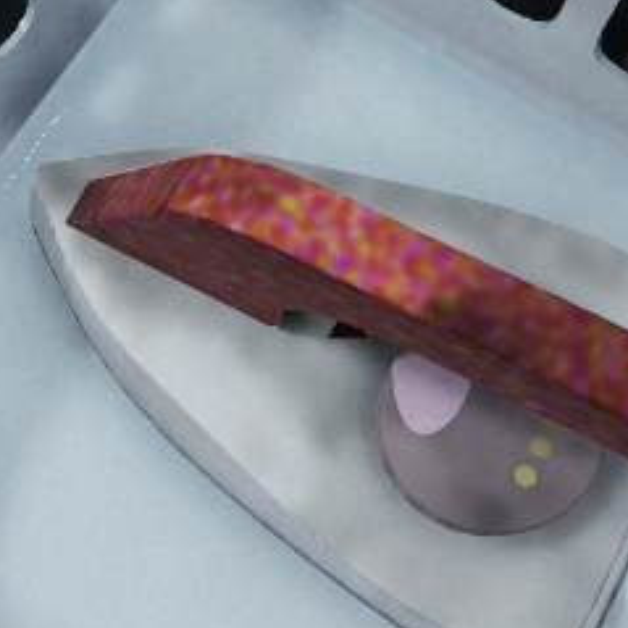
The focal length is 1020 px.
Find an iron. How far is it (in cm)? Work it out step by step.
Pixel: (214, 279)
Opposite edges: (254, 517), (480, 200)
Span in pixels = sqrt((480 - 254)**2 + (517 - 200)**2) = 389 px
True span ~ 6.7 cm
Distance from the camera = focal length * true span / span in pixels = 1020 * 6.7 / 389 = 17.6 cm
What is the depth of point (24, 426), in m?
0.199
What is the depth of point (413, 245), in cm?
12.3
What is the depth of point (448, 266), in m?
0.122
